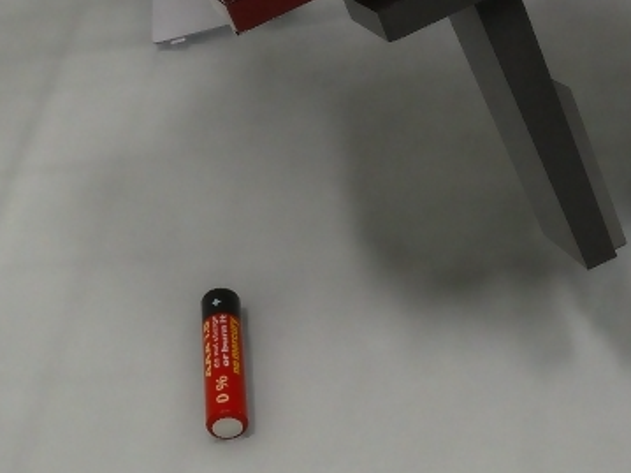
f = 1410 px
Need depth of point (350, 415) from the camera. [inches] Approximately 13.1 inches
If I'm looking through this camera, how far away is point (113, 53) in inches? Approximately 18.6 inches
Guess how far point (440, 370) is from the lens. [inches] Approximately 13.2 inches
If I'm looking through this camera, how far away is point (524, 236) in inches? Approximately 14.2 inches
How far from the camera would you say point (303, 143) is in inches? Approximately 16.2 inches
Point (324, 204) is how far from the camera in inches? Approximately 15.3 inches
